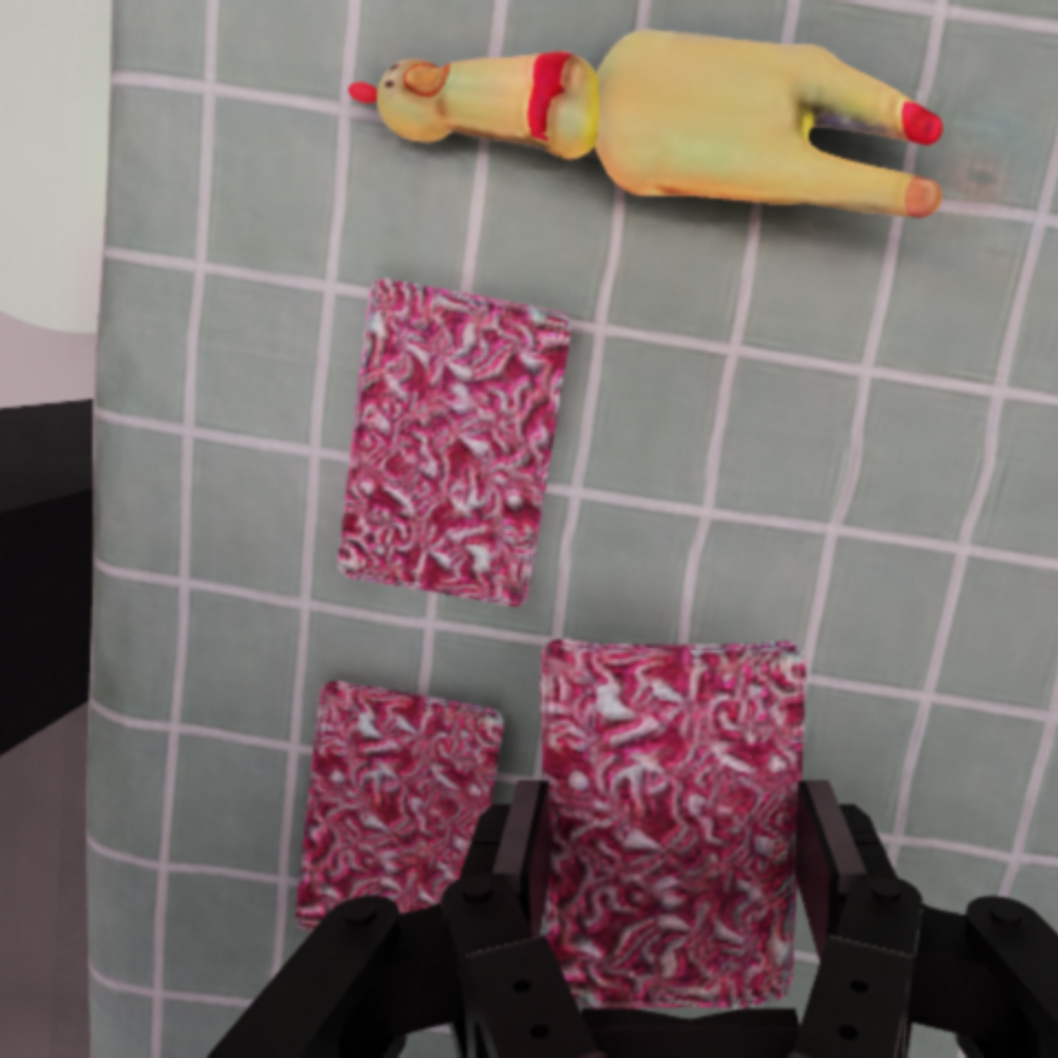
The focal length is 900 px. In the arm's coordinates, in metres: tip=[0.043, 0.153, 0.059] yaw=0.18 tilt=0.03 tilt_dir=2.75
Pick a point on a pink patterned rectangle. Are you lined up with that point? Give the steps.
Pink patterned rectangle: at (461, 481)
Where the gripper would land: (670, 685)
Offset right in the image ≈ -0.061 m
Offset up in the image ≈ 0.064 m
Image right, in the arm's axes = (cos(yaw), sin(yaw)) = (cos(0.18), sin(0.18)) = (0.984, 0.179)
Image up, in the arm's axes = (-sin(yaw), cos(yaw)) = (-0.179, 0.984)
Move = offset right × image right + offset up × image up = -0.061 × (0.984, 0.179) + 0.064 × (-0.179, 0.984) = (-0.071, 0.052) m
Goal = tip + move = (0.043, 0.153) + (-0.071, 0.052) = (-0.028, 0.205) m
Length of the move = √((-0.071)² + 0.052²) = 0.088 m
Lined up (within 0.02 m)? 0.088 ≥ 0.02, so no
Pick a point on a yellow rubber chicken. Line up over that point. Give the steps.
Yellow rubber chicken: at (644, 126)
Where the gripper would land: (670, 685)
Offset right in the image ≈ -0.007 m
Offset up in the image ≈ 0.154 m
Image right, in the arm's axes = (cos(yaw), sin(yaw)) = (cos(0.18), sin(0.18)) = (0.984, 0.179)
Image up, in the arm's axes = (-sin(yaw), cos(yaw)) = (-0.179, 0.984)
Move = offset right × image right + offset up × image up = -0.007 × (0.984, 0.179) + 0.154 × (-0.179, 0.984) = (-0.034, 0.150) m
Goal = tip + move = (0.043, 0.153) + (-0.034, 0.150) = (0.009, 0.303) m
Length of the move = √((-0.034)² + 0.150²) = 0.154 m
Lined up already (within 0.02 m)? 0.154 ≥ 0.02, so no
